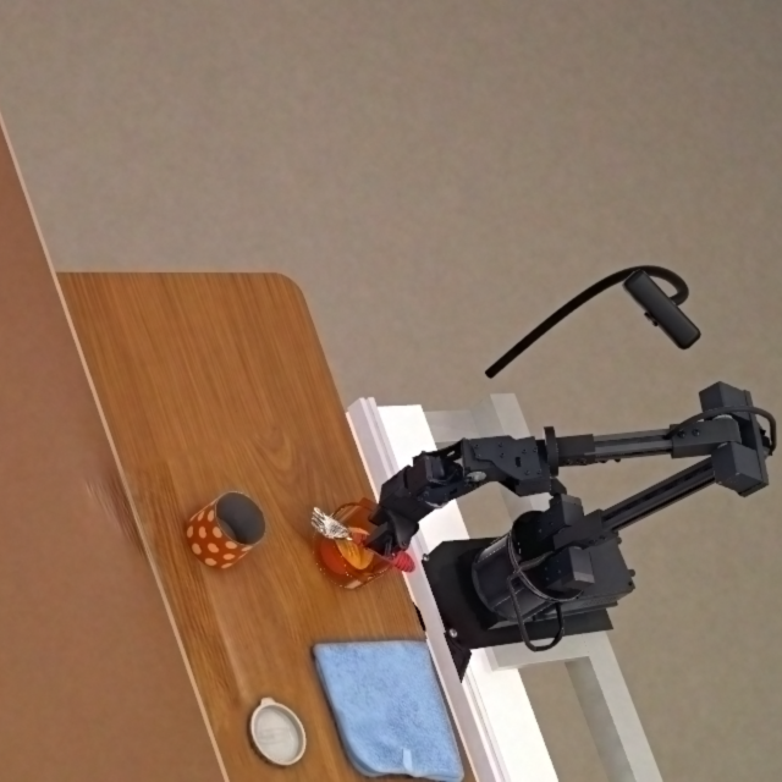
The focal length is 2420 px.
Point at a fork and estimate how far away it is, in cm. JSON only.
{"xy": [335, 527], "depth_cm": 251.5}
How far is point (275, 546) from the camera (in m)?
2.52
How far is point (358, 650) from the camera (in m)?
2.49
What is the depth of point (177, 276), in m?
2.62
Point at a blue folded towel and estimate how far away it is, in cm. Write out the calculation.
Pixel: (417, 731)
Endpoints: (367, 641), (406, 774)
Apparent size = sqrt((406 - 367)**2 + (774 - 641)**2) = 139 px
True size ~ 14.3 cm
Depth = focal length * true size / apparent size = 2420 * 14.3 / 139 = 249.0 cm
